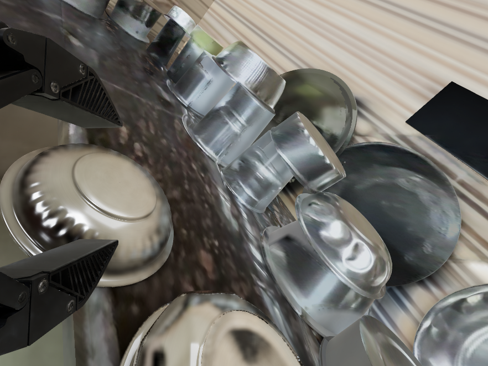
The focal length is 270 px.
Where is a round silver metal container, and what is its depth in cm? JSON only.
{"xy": [300, 152], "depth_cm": 42.8}
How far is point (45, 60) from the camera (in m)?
0.113
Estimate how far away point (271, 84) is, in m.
0.606
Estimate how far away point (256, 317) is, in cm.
23.8
